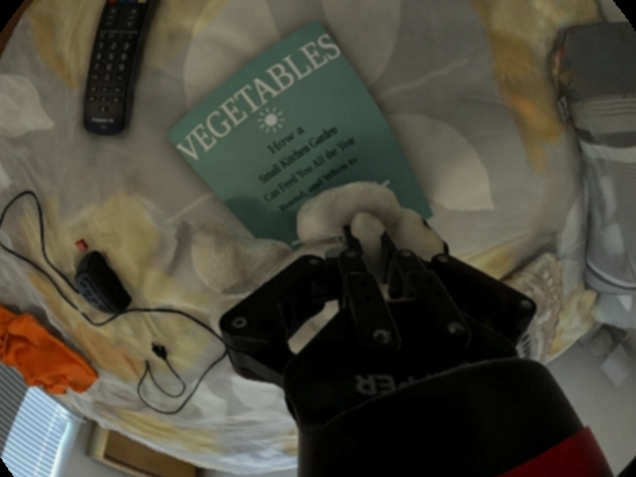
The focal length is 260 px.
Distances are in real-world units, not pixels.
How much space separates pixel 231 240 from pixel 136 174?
143mm

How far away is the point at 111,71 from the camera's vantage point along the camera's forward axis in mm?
159

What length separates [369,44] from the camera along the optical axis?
7.92 inches

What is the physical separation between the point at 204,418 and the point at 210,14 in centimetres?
78.5

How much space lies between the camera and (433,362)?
0.07 meters

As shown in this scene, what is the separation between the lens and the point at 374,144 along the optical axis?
0.712ft

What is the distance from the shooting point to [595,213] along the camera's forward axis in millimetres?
273

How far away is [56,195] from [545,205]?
69.5 cm

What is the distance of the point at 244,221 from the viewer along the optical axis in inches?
9.40

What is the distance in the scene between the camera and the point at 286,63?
0.18m

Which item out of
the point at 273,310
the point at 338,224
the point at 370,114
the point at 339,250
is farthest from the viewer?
the point at 370,114

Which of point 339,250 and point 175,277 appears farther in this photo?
point 175,277

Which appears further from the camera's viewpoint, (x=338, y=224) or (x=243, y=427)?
(x=243, y=427)

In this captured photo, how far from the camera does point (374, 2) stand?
182mm

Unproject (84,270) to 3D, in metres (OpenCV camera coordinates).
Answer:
(-0.307, 0.039, 0.249)

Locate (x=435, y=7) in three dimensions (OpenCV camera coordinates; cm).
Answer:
(12.3, -24.4, 18.2)

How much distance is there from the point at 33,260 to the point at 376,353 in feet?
1.76
